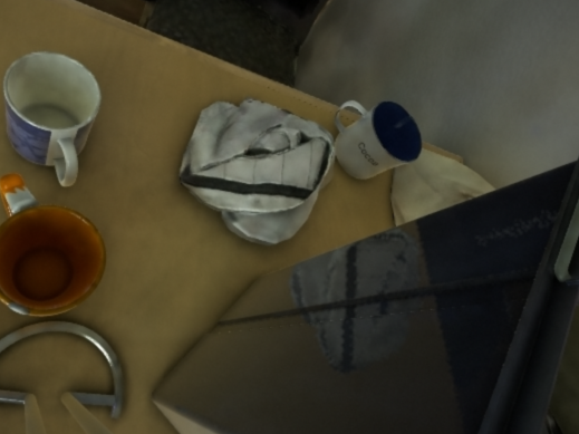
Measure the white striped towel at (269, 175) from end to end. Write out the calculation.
Actual span ≈ 17.9 cm
Endpoints: (189, 141), (316, 196)
Span in the image = √((316 - 189)² + (196 - 141)²) = 138 px
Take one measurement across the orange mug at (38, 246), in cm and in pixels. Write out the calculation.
Actual span ≈ 8.4 cm
Endpoints: (3, 303), (64, 206)
Span in the image = √((64 - 3)² + (303 - 206)²) = 115 px
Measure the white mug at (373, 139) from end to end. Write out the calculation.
Actual span ≈ 12.3 cm
Endpoints: (335, 139), (421, 139)
Span in the image = 421 - 335 = 86 px
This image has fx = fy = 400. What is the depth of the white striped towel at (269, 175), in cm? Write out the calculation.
Distance = focal length × actual span / span in the image = 400 × 17.9 / 138 = 51.9 cm
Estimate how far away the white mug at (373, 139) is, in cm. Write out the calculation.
Distance = focal length × actual span / span in the image = 400 × 12.3 / 86 = 57.2 cm
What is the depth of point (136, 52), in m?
0.511
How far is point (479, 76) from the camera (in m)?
0.823
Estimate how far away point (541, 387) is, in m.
0.123
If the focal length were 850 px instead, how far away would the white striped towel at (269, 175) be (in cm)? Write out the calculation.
Distance = focal length × actual span / span in the image = 850 × 17.9 / 138 = 110.3 cm
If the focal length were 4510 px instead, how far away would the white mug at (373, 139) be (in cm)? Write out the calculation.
Distance = focal length × actual span / span in the image = 4510 × 12.3 / 86 = 645.0 cm
